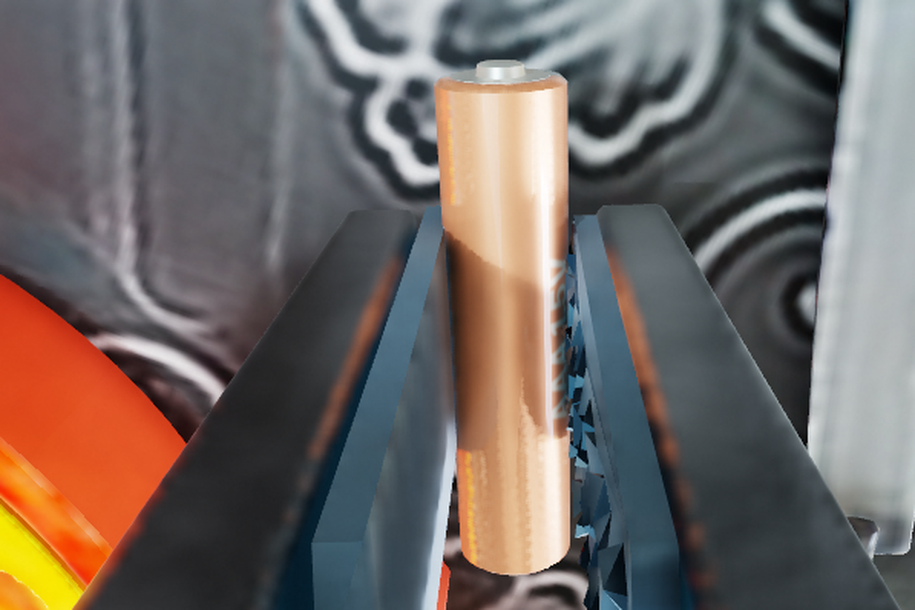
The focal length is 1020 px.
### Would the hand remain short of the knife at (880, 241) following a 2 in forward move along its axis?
No

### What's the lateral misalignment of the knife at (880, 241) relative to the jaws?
4.2 cm right, approximately.

